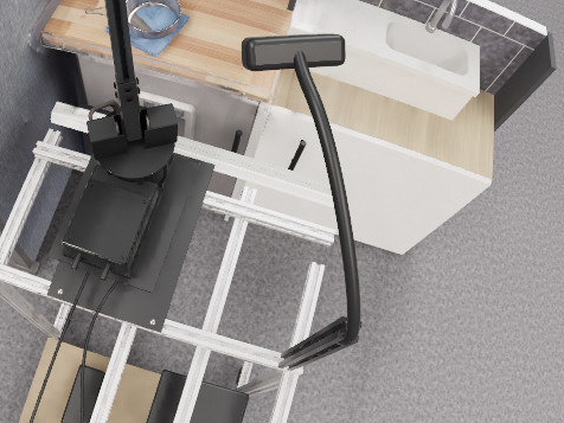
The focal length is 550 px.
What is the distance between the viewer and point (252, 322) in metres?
1.335

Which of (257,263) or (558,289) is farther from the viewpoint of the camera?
(558,289)

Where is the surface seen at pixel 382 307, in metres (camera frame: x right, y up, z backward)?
(0.264, -0.248, -1.420)

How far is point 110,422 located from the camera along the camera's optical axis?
109.6 centimetres

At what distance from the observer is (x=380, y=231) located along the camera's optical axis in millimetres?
1358

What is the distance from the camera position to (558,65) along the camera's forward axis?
1.937 metres

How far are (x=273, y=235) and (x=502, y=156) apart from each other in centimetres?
82.1

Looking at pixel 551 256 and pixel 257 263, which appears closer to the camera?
pixel 257 263

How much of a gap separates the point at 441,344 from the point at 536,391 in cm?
34.5

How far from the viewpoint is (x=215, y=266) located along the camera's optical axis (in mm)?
1368

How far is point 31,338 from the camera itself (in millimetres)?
1202

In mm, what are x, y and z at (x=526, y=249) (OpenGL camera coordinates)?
(752, -112, -1586)

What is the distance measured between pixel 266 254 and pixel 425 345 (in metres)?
0.490

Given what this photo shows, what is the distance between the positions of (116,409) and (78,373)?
0.378ft

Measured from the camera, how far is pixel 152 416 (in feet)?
2.897

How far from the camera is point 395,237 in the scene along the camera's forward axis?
4.492 ft

